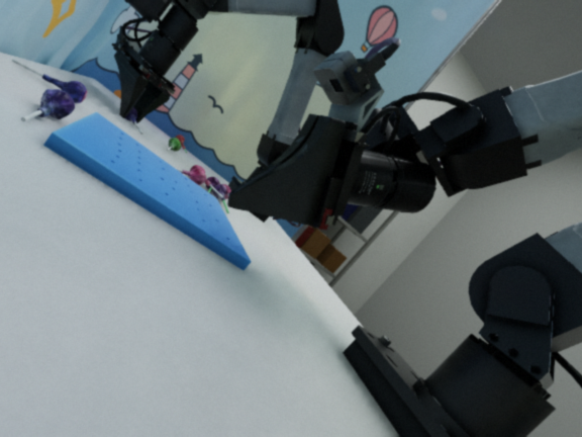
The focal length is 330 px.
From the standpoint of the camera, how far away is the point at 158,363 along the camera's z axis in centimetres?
12.8

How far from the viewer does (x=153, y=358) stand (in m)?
0.128

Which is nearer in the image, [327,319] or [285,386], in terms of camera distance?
[285,386]

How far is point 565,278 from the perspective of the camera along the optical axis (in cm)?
24.3

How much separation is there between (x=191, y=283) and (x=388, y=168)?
0.735ft

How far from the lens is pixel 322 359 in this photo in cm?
27.3

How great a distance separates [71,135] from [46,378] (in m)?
0.216

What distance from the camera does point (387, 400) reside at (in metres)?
0.278

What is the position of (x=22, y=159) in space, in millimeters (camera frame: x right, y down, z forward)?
(-159, -35, 181)

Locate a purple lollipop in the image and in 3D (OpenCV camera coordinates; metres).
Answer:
(53, 106), at (-0.209, -0.098, 0.271)

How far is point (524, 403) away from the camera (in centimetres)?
23.4

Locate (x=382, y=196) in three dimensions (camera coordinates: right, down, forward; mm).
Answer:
(89, -22, 345)

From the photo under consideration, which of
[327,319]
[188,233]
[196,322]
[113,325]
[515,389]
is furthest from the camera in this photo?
[327,319]

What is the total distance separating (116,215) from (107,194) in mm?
30

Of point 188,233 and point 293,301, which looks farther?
point 293,301

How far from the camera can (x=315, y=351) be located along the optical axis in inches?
10.92

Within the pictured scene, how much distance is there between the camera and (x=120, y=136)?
370 mm

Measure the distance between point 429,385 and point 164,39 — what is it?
0.618 m

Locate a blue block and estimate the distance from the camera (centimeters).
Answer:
(191, 212), 31.0 centimeters
